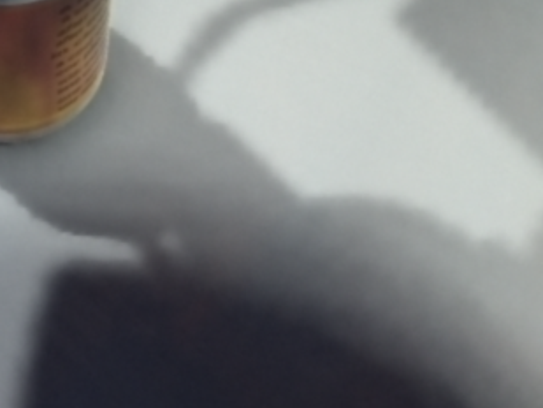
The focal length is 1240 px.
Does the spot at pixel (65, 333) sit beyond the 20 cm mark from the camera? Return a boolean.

True

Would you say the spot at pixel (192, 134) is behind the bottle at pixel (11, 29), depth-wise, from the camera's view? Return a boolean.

True

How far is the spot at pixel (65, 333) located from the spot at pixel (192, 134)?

6.1 cm.

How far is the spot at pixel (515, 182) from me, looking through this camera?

32.5 cm.

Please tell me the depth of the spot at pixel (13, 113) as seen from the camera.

28.7 cm.

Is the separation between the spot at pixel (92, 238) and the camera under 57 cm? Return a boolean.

True

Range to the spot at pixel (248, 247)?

30.5 cm.

